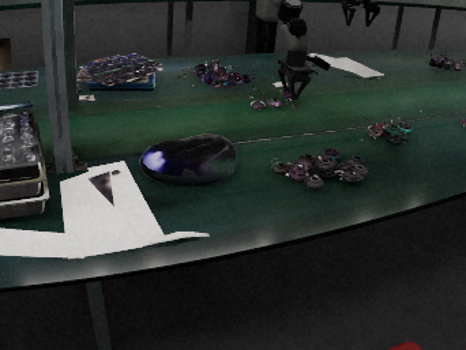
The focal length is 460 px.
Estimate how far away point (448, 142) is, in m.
1.171
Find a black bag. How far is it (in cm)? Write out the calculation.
Position in the image: (191, 151)
Edge pixels: (141, 170), (236, 154)
Size in pixels = sqrt((236 - 141)^2 + (170 - 154)^2) = 96 px
True size ≈ 20.9 cm
Distance from the camera = focal length * true size / size in pixels = 460 * 20.9 / 96 = 100.1 cm
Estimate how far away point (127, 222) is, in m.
0.791
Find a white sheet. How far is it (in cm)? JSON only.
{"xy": [86, 213], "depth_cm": 80.4}
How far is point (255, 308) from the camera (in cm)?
153.9
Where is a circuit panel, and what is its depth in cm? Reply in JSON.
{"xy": [128, 64], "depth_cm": 141.1}
